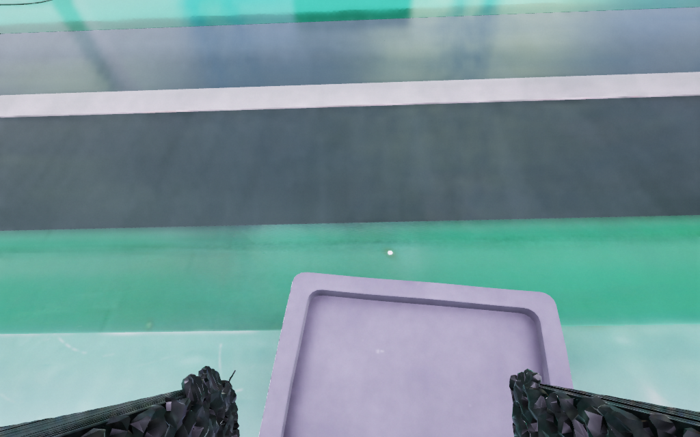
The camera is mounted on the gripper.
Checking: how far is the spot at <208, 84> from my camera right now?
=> 0.535 m
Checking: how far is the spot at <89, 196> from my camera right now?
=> 0.420 m
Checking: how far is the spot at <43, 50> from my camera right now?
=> 0.606 m
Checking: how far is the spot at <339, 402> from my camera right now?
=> 0.214 m
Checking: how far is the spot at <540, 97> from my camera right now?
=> 0.487 m
